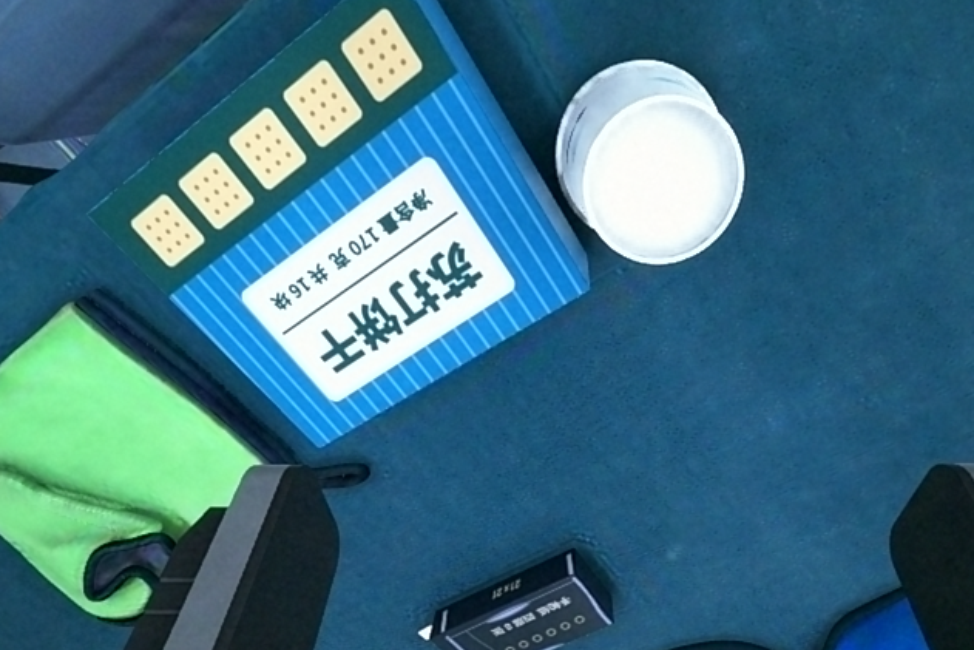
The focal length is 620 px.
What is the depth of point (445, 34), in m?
0.240
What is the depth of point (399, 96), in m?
0.233
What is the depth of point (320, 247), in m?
0.260
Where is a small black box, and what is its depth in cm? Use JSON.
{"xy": [524, 615], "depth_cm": 40.6}
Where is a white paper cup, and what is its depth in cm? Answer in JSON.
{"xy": [658, 169], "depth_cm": 20.8}
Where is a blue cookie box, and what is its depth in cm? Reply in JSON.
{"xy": [318, 176], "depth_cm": 24.7}
